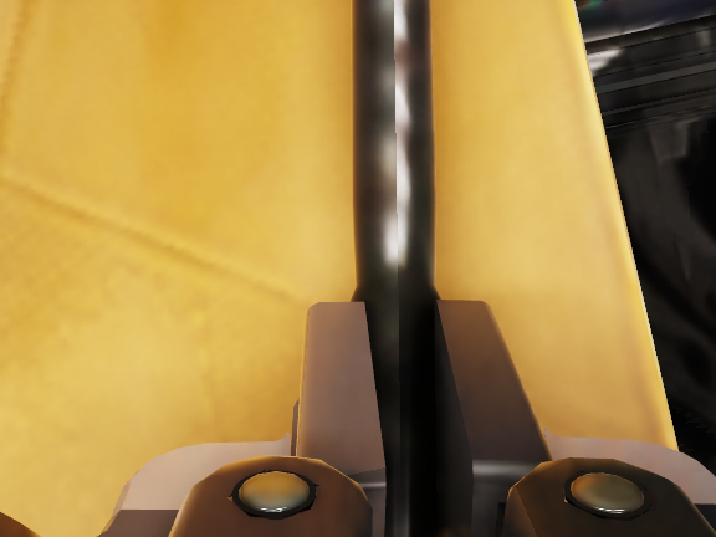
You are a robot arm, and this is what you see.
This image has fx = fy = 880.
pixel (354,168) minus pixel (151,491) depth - 4 centimeters.
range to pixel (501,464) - 6 centimeters.
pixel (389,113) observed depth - 10 centimeters.
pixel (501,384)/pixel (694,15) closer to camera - Pixel (501,384).
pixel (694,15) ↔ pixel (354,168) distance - 96 centimeters.
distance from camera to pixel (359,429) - 7 centimeters.
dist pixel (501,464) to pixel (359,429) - 1 centimeter.
